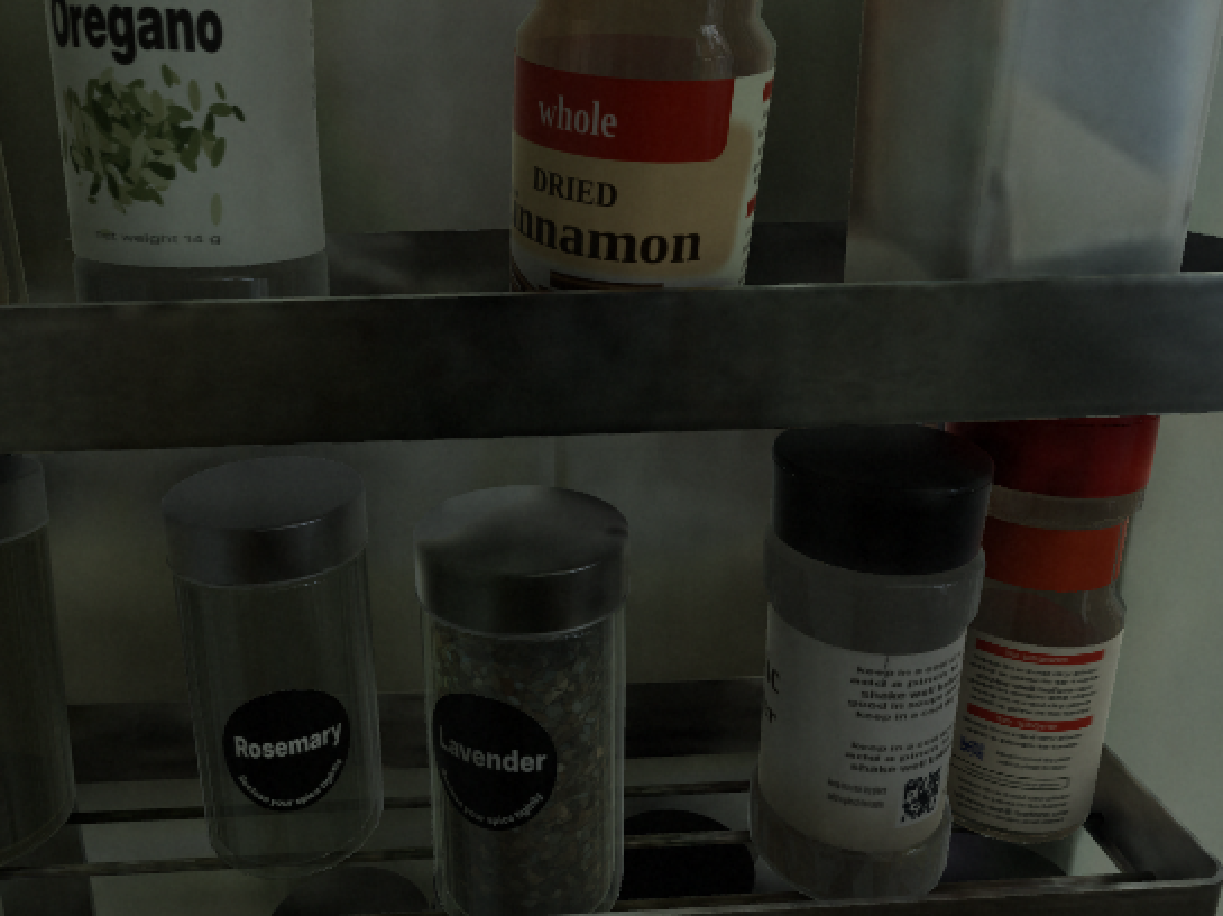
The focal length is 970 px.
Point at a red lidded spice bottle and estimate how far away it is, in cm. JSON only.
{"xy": [615, 189], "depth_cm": 15.4}
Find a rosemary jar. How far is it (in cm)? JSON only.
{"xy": [290, 517], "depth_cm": 20.4}
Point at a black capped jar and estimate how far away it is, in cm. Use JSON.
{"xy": [849, 791], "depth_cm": 20.8}
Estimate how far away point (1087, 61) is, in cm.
15.6
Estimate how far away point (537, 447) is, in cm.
25.7
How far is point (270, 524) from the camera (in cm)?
20.1
